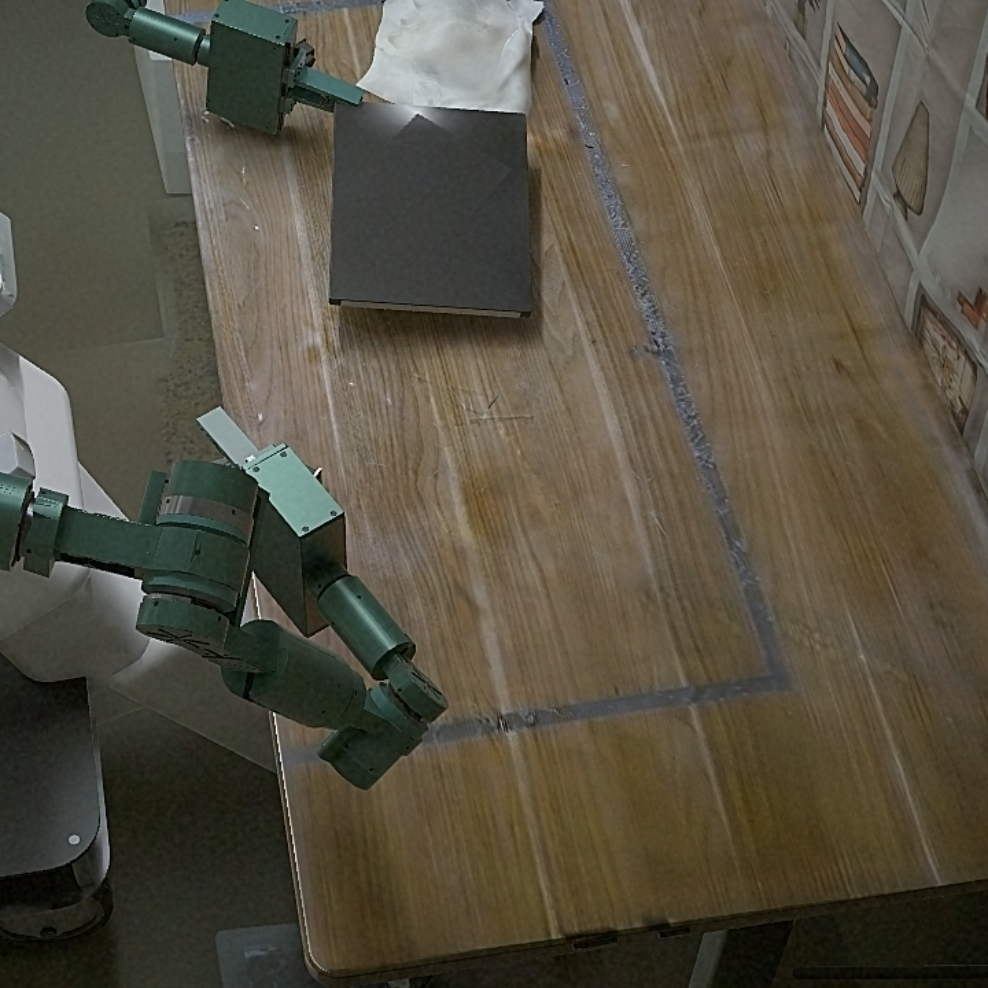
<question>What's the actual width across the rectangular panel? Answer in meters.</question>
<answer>Roughly 0.22 meters</answer>
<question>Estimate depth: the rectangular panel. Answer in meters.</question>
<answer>Roughly 2.21 meters</answer>
